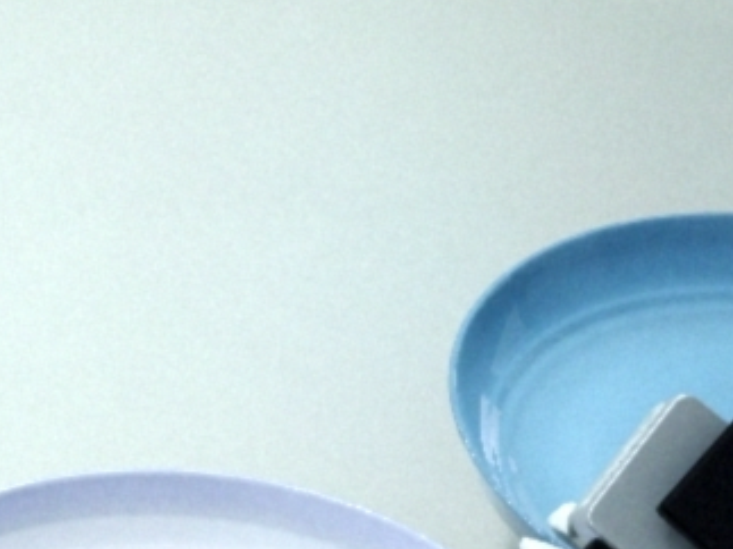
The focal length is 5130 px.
Q1. depth of the spot at pixel (246, 166)
Tell me briefly.
A1. 1.6 meters.

Q2. Tell me the distance from the viewpoint to the spot at pixel (375, 46). Tell me briefly.
A2. It's 1.6 meters away.

Q3. the spot at pixel (625, 141) or the spot at pixel (457, 386) nearer to camera
Tell me briefly.
A3. The spot at pixel (457, 386) is nearer.

Q4. depth of the spot at pixel (26, 400)
Tell me briefly.
A4. Around 1.4 meters.

Q5. How much is the distance from the spot at pixel (246, 166) to the spot at pixel (343, 14)? Tell me briefly.
A5. Estimated: 0.1 meters.

Q6. Camera distance of the spot at pixel (293, 7)? Tell me briefly.
A6. About 1.6 meters.

Q7. Can you tell how far the spot at pixel (343, 14) is from the camera? Tell me briefly.
A7. Roughly 1.6 meters.

